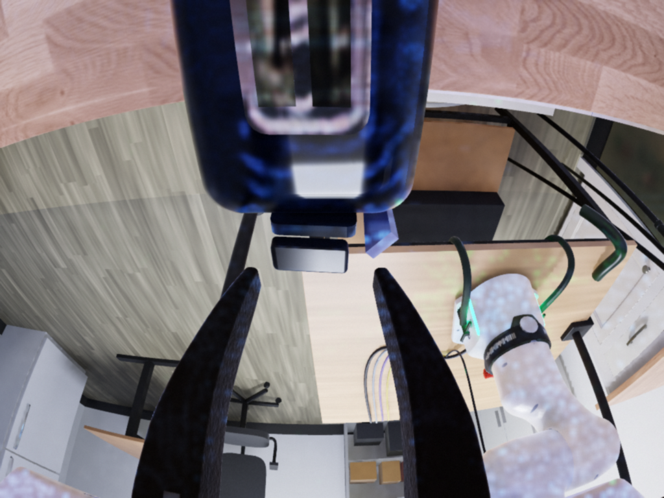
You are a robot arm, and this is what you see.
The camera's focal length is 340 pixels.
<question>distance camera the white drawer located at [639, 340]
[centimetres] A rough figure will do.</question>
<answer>about 89 centimetres</answer>
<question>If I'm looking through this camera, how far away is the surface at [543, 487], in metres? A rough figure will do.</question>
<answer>about 0.31 metres</answer>
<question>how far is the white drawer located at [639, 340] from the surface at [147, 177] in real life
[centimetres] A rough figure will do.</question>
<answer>about 212 centimetres</answer>
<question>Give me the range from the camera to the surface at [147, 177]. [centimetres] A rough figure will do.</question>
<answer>about 134 centimetres</answer>
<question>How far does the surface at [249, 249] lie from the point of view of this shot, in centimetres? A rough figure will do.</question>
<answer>about 165 centimetres</answer>
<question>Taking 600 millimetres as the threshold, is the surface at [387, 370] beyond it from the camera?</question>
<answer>yes</answer>
